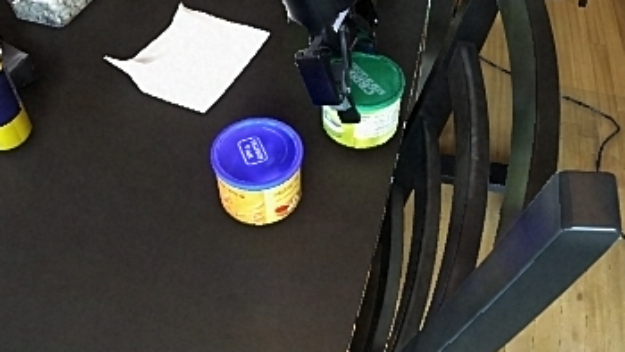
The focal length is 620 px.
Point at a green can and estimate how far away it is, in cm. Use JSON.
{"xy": [384, 125], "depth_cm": 63.3}
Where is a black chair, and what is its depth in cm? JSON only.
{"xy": [563, 217], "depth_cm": 24.8}
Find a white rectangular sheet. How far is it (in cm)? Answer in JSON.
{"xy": [220, 52], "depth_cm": 79.4}
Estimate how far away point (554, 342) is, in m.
1.218
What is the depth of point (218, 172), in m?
0.574
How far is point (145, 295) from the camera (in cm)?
56.5
